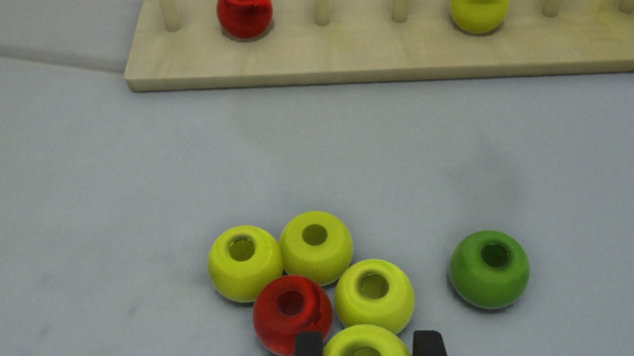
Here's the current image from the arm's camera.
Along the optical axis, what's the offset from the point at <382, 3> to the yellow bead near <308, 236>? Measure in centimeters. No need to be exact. about -9 cm
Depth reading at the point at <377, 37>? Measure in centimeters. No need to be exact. about 30 cm
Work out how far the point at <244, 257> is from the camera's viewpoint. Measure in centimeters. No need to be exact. about 23 cm
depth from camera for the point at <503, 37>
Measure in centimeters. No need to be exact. about 30 cm
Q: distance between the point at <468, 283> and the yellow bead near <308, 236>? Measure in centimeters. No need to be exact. about 6 cm
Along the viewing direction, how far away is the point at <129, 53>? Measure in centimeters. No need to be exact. about 30 cm
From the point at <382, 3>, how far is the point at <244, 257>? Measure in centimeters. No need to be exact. about 16 cm
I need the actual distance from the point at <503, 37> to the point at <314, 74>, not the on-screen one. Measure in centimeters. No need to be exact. about 10 cm
